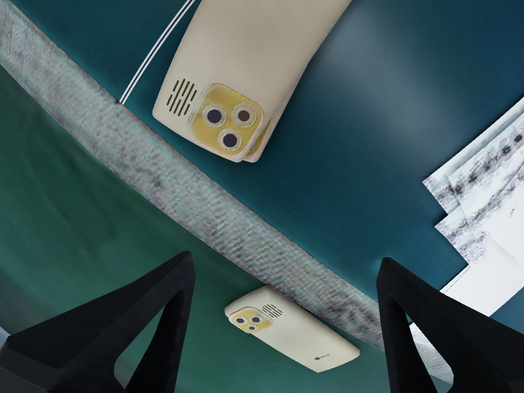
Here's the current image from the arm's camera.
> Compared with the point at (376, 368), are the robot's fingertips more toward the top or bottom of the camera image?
Top
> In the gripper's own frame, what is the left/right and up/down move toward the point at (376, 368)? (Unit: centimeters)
9.4 centimeters to the right, 23.5 centimeters down
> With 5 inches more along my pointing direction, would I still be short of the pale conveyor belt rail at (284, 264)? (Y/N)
N
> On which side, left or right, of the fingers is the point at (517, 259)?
Right
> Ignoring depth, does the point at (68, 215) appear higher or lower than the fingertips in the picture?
Higher
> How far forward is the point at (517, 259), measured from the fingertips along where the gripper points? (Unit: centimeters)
6.5 centimeters
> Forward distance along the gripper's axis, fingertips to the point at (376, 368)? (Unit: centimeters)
8.1 centimeters
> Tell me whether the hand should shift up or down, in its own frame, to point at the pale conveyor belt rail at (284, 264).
Down
